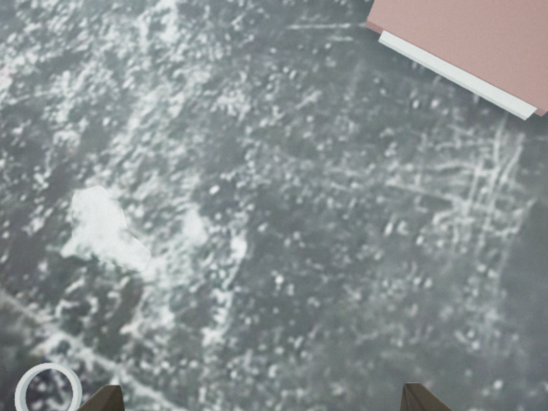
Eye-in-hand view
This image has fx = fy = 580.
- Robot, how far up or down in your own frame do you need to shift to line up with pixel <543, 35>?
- 0.046 m up
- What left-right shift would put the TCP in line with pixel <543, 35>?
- 0.095 m right
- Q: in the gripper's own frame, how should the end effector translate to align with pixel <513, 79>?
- 0.083 m right / 0.034 m up
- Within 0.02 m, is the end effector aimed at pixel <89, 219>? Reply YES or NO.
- NO
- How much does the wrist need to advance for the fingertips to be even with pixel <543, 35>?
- 0.122 m
